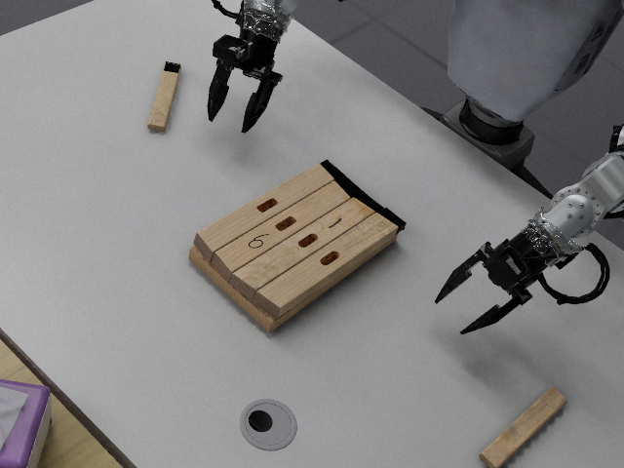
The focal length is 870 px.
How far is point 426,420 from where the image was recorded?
37.64 inches

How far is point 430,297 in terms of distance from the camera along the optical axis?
1.077 m

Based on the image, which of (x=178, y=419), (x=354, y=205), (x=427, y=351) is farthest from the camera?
(x=354, y=205)

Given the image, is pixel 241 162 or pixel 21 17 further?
pixel 21 17

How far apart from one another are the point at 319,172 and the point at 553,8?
0.353 meters

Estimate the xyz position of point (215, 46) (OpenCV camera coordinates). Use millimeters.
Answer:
(-119, -232, 1081)

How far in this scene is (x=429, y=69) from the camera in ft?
8.807

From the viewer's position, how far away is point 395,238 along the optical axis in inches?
44.22

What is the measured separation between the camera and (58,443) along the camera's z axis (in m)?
0.852

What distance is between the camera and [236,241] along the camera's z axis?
1019mm

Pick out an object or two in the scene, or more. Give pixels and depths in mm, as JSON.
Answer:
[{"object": "short wooden crossbar", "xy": [164, 104], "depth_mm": 1196}, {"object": "tissue box", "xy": [36, 406], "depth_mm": 805}, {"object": "slotted wooden plank", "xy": [302, 210], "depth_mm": 1076}]

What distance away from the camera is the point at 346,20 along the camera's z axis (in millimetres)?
2771

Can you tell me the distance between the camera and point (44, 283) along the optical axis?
0.972 metres

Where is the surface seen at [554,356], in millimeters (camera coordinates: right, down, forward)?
(292, 148, 1055)

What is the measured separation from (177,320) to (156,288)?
0.050 meters

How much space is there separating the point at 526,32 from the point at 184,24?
1.729 ft

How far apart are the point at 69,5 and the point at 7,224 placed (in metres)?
1.711

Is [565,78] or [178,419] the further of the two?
[565,78]
